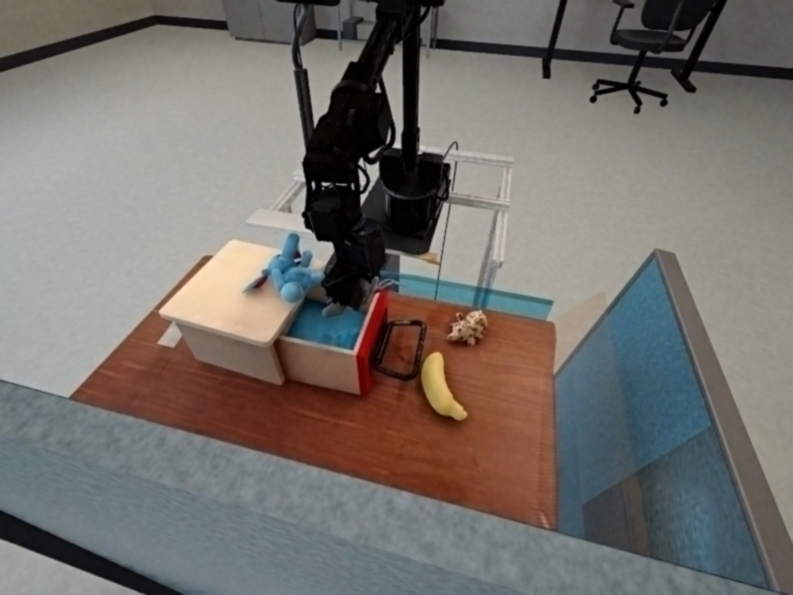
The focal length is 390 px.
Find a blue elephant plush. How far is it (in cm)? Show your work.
Position in the image: (291, 275)
Opposite edges: (269, 263), (305, 291)
Apparent size = √((305 - 269)² + (291 - 263)²) = 46 px
Physical size ≈ 5.8 cm
Depth = focal length · physical size / apparent size = 390 · 5.8 / 46 = 49.2 cm
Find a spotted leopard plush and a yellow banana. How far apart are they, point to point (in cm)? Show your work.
Spotted leopard plush: pixel (471, 329), depth ≈ 55.8 cm
Yellow banana: pixel (436, 384), depth ≈ 48.4 cm
Difference across the image ≈ 8.5 cm
Depth difference = 55.8 - 48.4 = 7.4 cm
Total distance = √(difference across the image² + depth difference²) = √(8.5² + 7.4²) = 11.3 cm
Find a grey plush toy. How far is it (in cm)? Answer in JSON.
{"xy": [369, 287], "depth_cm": 44.3}
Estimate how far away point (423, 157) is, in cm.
65.7
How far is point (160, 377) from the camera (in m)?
0.518
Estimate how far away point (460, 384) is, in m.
0.520
